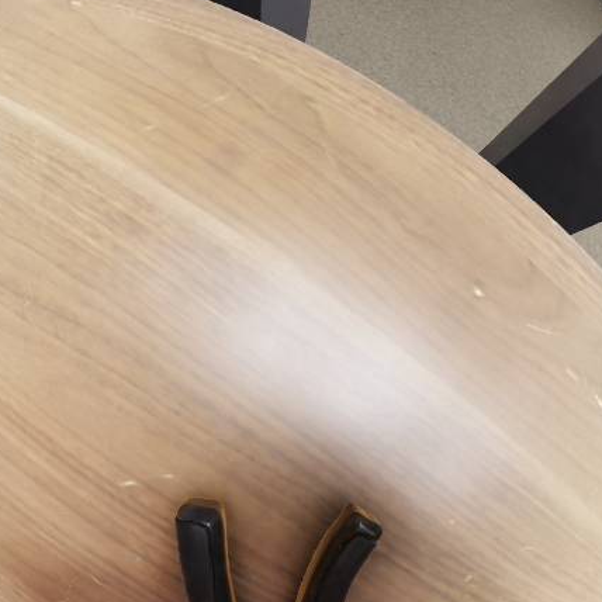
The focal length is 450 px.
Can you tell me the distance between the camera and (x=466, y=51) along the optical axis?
49.69 inches

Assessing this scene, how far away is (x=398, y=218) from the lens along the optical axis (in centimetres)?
19.9

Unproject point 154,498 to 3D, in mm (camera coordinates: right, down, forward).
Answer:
(-63, 83, 169)

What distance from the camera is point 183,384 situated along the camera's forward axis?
17.8 cm

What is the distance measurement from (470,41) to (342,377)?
1.530 metres

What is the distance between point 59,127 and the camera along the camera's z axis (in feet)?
0.631

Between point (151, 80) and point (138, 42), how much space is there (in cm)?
3.0

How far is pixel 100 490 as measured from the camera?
16.7 centimetres

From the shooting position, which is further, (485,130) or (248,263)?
(485,130)

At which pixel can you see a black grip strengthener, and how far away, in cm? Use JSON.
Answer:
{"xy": [211, 574], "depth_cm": 14.4}

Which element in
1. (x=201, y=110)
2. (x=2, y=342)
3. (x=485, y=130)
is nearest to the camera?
(x=2, y=342)

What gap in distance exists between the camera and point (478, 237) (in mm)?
202

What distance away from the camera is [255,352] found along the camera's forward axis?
7.22 inches

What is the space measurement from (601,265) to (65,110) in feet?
4.757

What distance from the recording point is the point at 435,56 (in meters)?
1.242

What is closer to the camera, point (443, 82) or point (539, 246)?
point (539, 246)

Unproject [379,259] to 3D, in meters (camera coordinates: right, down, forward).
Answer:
(0.034, -0.019, 0.195)

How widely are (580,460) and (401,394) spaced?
110mm
